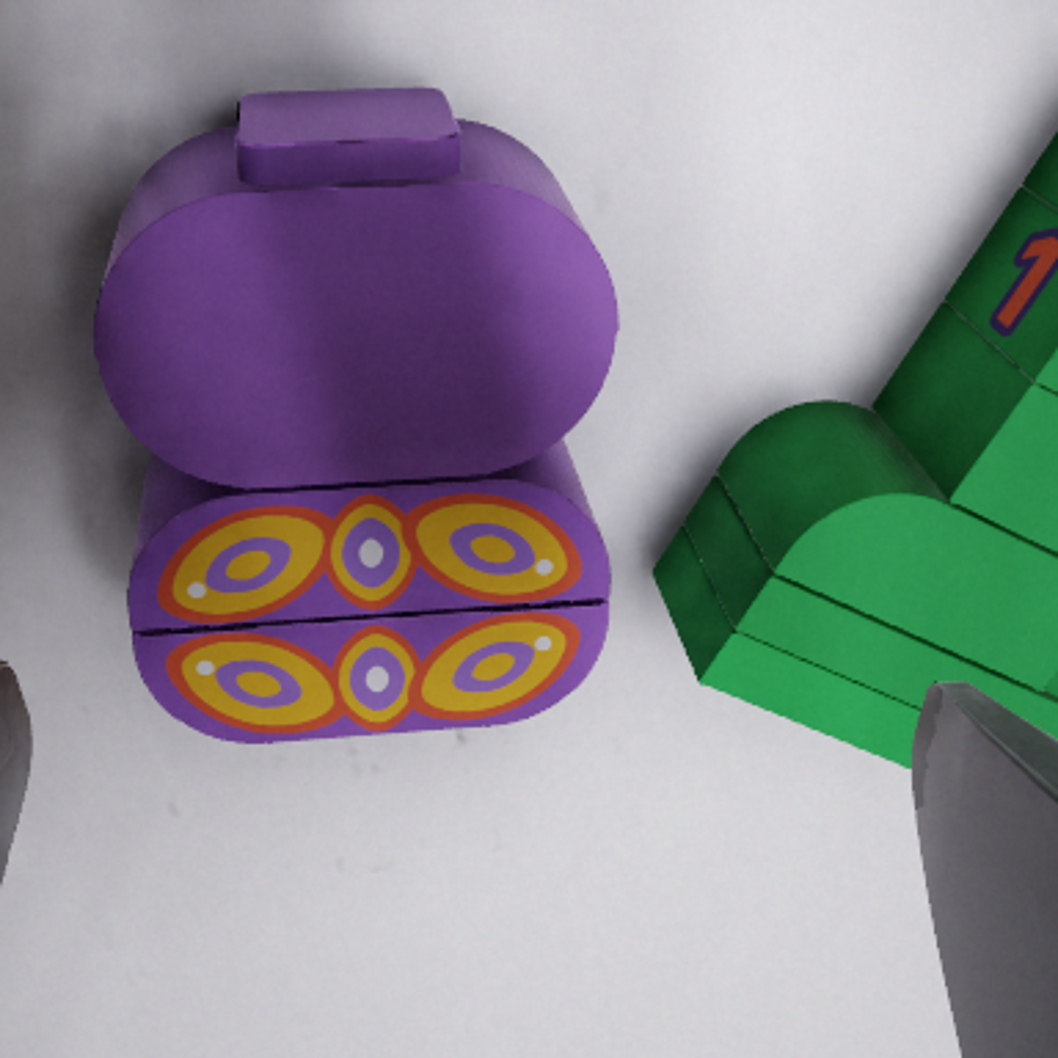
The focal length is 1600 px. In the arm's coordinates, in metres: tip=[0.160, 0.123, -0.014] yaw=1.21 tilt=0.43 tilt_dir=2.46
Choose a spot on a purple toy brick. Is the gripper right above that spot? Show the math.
Purple toy brick: pixel (519, 555)
Where the gripper would land: (407, 395)
Gap right in the picture: about 0.014 m
Gap up in the picture: about -0.023 m
Picture right, in the arm's axes = (cos(yaw), sin(yaw)) = (cos(1.21), sin(1.21)) = (0.353, 0.936)
Picture up, in the arm's axes = (-sin(yaw), cos(yaw)) = (-0.936, 0.353)
Move = gap right * picture right + gap up * picture up = 0.014 * (0.353, 0.936) + (-0.023) * (-0.936, 0.353) = (0.026, 0.005) m
New position = tip + move = (0.160, 0.123) + (0.026, 0.005) = (0.186, 0.128) m
Length of the move = sqrt(0.026^2 + 0.005^2) = 0.026 m
Lined up (within 0.02 m)? 0.026 >= 0.02, so no
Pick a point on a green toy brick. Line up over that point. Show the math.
Green toy brick: pixel (899, 541)
Where the gripper would land: (407, 395)
Gap right in the picture: about 0.066 m
Gap up in the picture: about -0.024 m
Picture right, in the arm's axes = (cos(yaw), sin(yaw)) = (cos(1.21), sin(1.21)) = (0.353, 0.936)
Picture up, in the arm's axes = (-sin(yaw), cos(yaw)) = (-0.936, 0.353)
Move = gap right * picture right + gap up * picture up = 0.066 * (0.353, 0.936) + (-0.024) * (-0.936, 0.353) = (0.046, 0.053) m
New position = tip + move = (0.160, 0.123) + (0.046, 0.053) = (0.206, 0.176) m
Length of the move = sqrt(0.046^2 + 0.053^2) = 0.070 m
Lined up before moving (within 0.02 m)? 0.070 >= 0.02, so no
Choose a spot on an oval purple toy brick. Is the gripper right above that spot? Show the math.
Oval purple toy brick: pixel (425, 337)
Where the gripper would land: (407, 395)
Gap right in the picture: about 0.002 m
Gap up in the picture: about 0.007 m
Picture right, in the arm's axes = (cos(yaw), sin(yaw)) = (cos(1.21), sin(1.21)) = (0.353, 0.936)
Picture up, in the arm's axes = (-sin(yaw), cos(yaw)) = (-0.936, 0.353)
Move = gap right * picture right + gap up * picture up = 0.002 * (0.353, 0.936) + 0.007 * (-0.936, 0.353) = (-0.006, 0.004) m
New position = tip + move = (0.160, 0.123) + (-0.006, 0.004) = (0.154, 0.127) m
Length of the move = sqrt((-0.006)^2 + 0.004^2) = 0.007 m
Lined up (within 0.02 m)? 0.007 < 0.02, so yes
